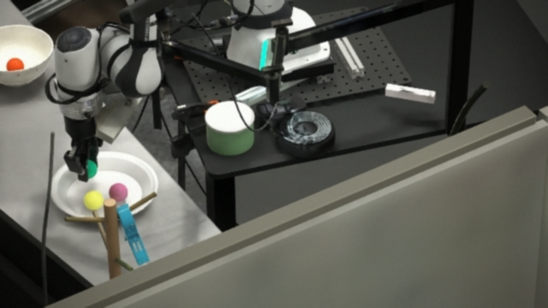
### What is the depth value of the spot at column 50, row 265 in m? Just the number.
3.15

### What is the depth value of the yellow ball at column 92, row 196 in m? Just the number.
4.03

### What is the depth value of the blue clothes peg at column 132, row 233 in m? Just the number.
3.59

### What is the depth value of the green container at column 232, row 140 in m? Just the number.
4.08

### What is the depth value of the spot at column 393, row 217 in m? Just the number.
2.79

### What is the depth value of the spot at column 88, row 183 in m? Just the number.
4.12

